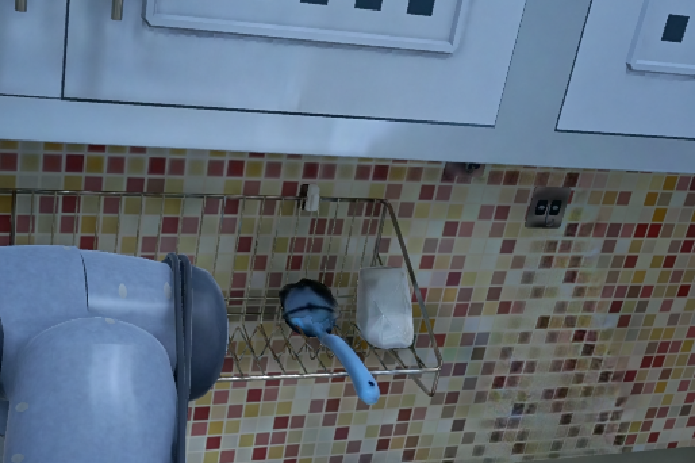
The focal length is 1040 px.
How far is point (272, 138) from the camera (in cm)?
91.4
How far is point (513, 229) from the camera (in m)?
1.477
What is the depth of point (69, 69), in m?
0.829
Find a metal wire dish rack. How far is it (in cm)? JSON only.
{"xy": [307, 198], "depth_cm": 132.6}
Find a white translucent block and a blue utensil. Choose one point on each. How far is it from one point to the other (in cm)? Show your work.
White translucent block: pixel (376, 316), depth ≈ 125.7 cm
Blue utensil: pixel (314, 299), depth ≈ 128.7 cm
Difference in the image plane ≈ 7.7 cm
Depth difference = 128.7 − 125.7 = 3.0 cm
Straight-line distance = √(difference in the image plane² + depth difference²) = √(7.7² + 3.0²) = 8.3 cm
